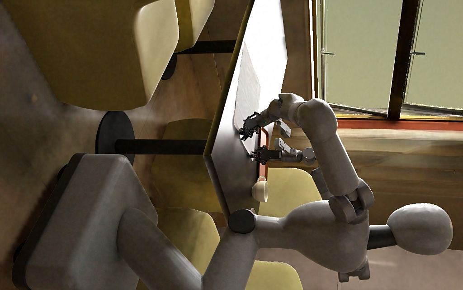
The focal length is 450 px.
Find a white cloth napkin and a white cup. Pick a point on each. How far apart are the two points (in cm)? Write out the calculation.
White cloth napkin: pixel (247, 76), depth ≈ 205.7 cm
White cup: pixel (260, 192), depth ≈ 212.2 cm
Difference in the image plane ≈ 53.4 cm
Depth difference = 212.2 - 205.7 = 6.5 cm
Total distance = √(difference in the image plane² + depth difference²) = √(53.4² + 6.5²) = 53.8 cm
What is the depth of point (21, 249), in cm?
153.1
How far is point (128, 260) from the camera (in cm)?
166.9
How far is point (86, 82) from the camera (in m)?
1.669
